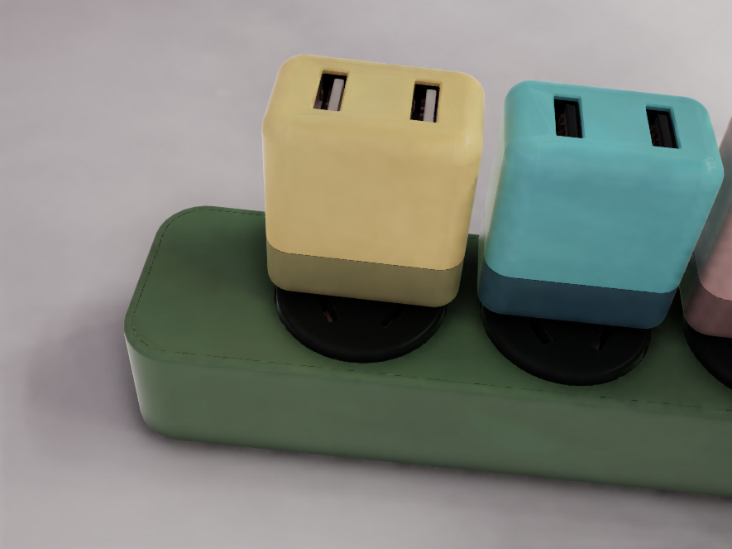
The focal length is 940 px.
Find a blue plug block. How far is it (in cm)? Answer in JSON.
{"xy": [609, 200], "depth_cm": 17.4}
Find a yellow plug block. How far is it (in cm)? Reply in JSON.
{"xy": [356, 164], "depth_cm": 17.1}
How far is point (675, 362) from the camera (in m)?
0.199
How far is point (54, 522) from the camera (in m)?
0.193
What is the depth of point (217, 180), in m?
0.271
